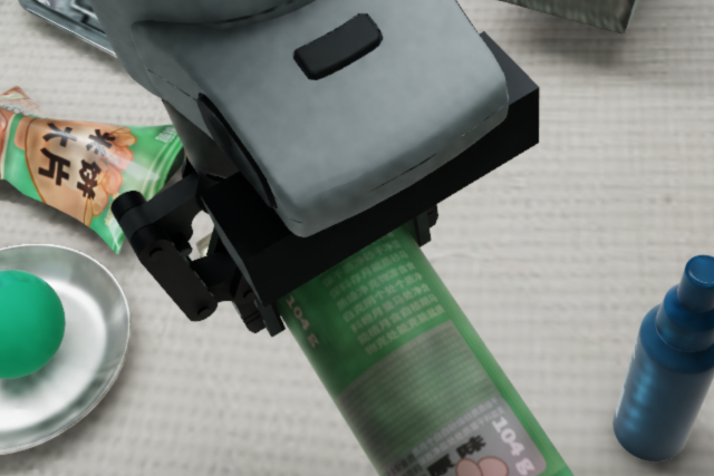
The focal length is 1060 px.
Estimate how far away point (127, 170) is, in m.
0.669
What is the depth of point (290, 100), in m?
0.252
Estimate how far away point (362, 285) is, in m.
0.407
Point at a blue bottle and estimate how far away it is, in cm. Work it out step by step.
Pixel: (646, 417)
Edges: (626, 372), (704, 400)
Size in the image = sqrt((704 - 626)^2 + (400 - 372)^2) = 83 px
Actual size: about 3.8 cm
Distance = focal length * actual size / size in the image = 1060 * 3.8 / 83 = 48.5 cm
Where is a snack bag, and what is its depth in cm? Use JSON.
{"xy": [112, 157], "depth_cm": 66.9}
